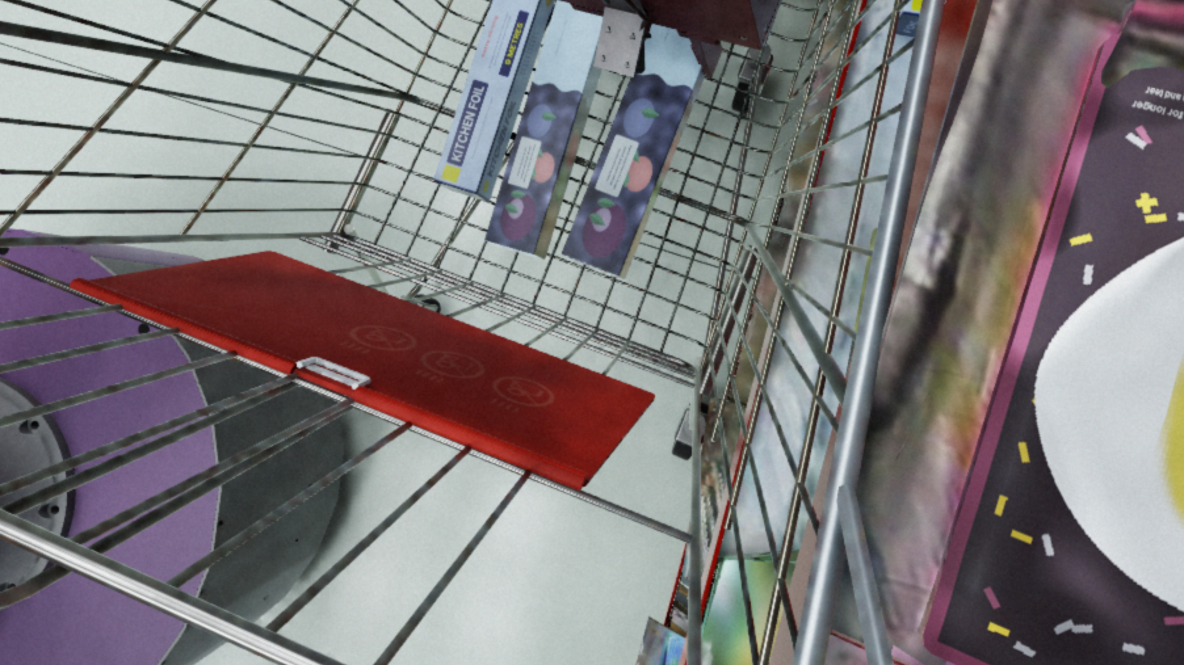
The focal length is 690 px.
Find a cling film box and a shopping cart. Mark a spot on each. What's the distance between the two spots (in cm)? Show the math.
Cling film box: at (639, 138), depth ≈ 46.6 cm
Shopping cart: at (479, 378), depth ≈ 38.0 cm
Difference in the image plane ≈ 17.6 cm
Depth difference = 46.6 - 38.0 = 8.6 cm
Straight-line distance = √(difference in the image plane² + depth difference²) = √(17.6² + 8.6²) = 19.6 cm
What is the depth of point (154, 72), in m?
1.037
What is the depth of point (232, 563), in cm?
72.9
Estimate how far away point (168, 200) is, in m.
1.025
